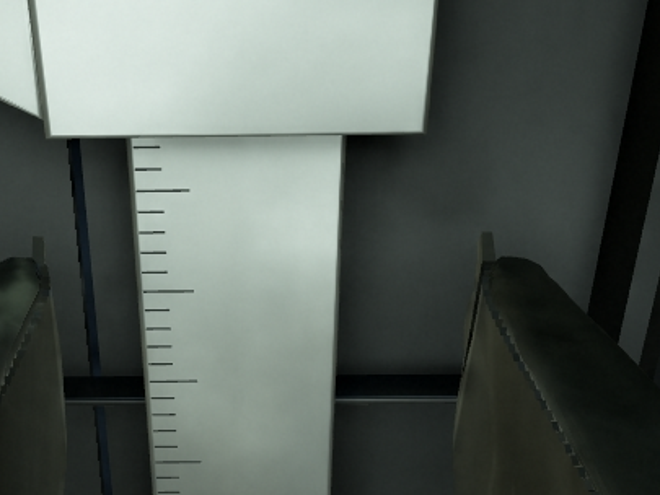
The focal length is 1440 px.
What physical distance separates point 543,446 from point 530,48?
0.037 meters

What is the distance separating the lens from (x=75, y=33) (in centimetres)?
9.5

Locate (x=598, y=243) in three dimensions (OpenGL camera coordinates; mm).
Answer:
(22, 0, -120)

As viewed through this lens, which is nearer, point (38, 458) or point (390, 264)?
point (38, 458)

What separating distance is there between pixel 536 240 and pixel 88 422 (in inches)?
1.72

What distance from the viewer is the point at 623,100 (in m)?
0.111

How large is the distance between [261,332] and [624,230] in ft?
0.097

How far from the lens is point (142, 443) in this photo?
5.22 inches

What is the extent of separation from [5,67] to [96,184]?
18 millimetres

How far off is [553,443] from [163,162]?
3.9 cm

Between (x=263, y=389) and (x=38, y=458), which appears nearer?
(x=38, y=458)

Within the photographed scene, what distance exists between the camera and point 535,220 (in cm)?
11.8

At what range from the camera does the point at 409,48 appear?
0.319ft

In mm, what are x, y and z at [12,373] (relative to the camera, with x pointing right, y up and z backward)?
(-19, -8, -86)

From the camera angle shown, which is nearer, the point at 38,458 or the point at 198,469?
the point at 38,458

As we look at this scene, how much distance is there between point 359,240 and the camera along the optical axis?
0.389 ft

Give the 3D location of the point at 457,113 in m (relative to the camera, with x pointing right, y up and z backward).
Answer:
(0.010, 0.010, -0.111)

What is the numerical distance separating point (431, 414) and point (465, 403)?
1.11 inches

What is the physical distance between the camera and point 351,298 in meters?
0.123

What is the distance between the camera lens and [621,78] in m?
0.110

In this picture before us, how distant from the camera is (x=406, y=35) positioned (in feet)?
0.317
